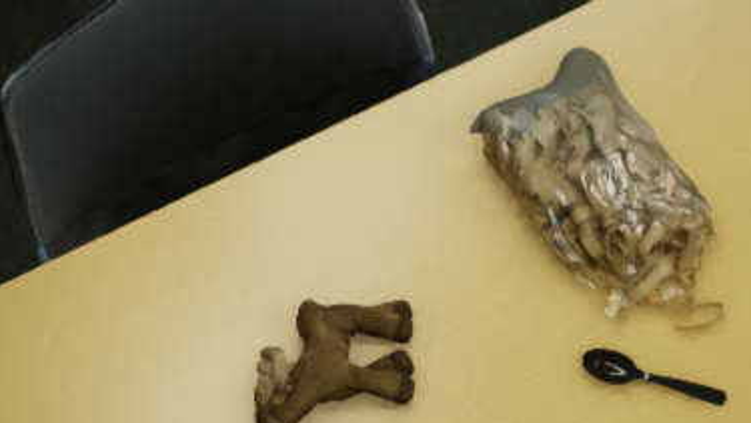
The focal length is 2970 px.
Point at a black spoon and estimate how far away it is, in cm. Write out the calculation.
Pixel: (609, 365)
Opposite edges: (582, 359), (726, 395)
Apparent size = √((726 - 582)² + (395 - 359)²) = 148 px
Actual size ≈ 15.6 cm
Depth = focal length × actual size / apparent size = 2970 × 15.6 / 148 = 313.1 cm
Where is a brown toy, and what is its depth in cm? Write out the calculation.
Pixel: (391, 319)
Opposite edges: (256, 383), (414, 383)
Apparent size = 414 - 256 = 158 px
Actual size ≈ 16.7 cm
Depth = focal length × actual size / apparent size = 2970 × 16.7 / 158 = 313.9 cm
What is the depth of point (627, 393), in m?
3.138
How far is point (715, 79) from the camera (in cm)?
325.7
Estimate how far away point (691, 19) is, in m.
3.283
